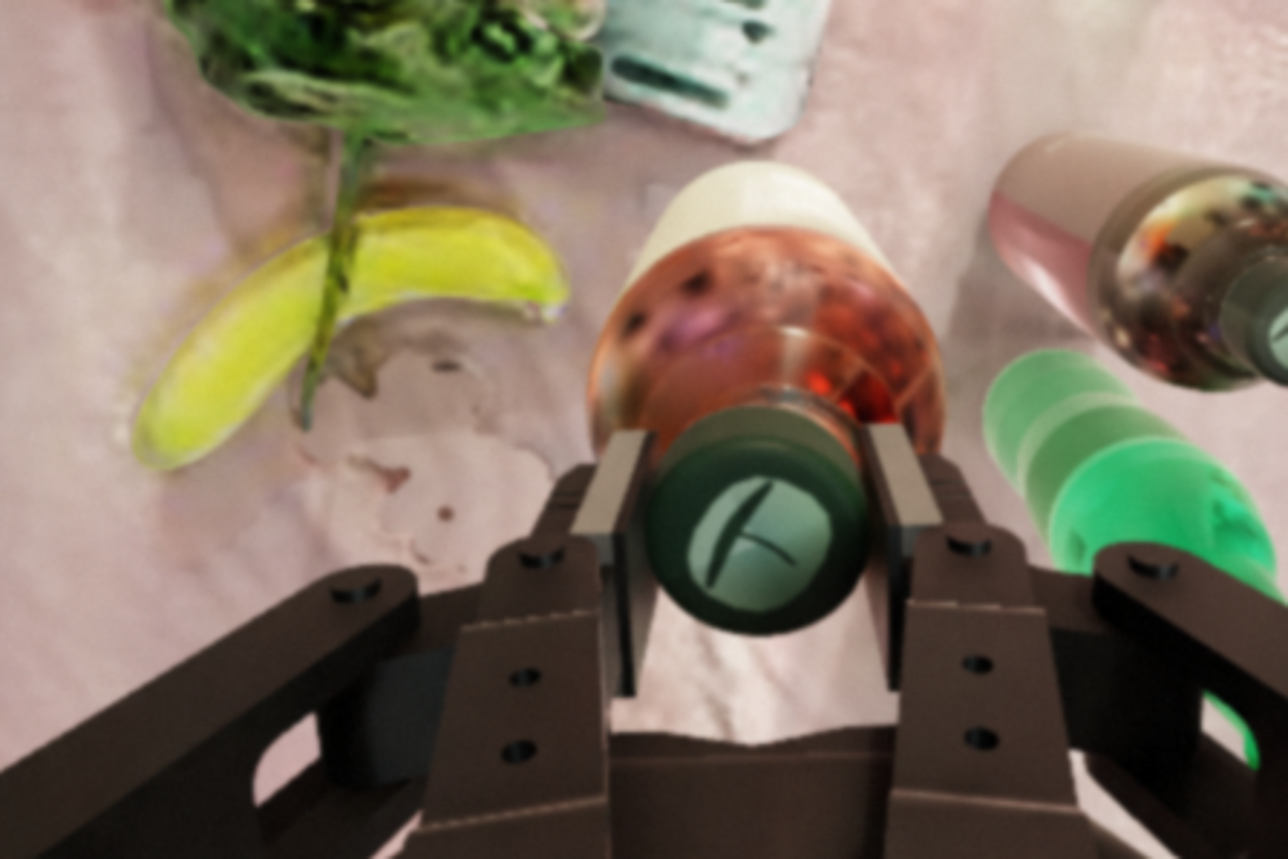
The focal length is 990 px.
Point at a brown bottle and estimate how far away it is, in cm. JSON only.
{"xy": [1139, 234], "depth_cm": 26.0}
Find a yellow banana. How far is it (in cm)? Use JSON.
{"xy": [200, 390], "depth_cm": 38.1}
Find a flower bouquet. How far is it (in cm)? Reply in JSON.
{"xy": [531, 76], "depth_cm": 35.3}
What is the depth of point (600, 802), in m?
0.063
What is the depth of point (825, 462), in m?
0.130
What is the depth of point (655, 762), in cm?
7.8
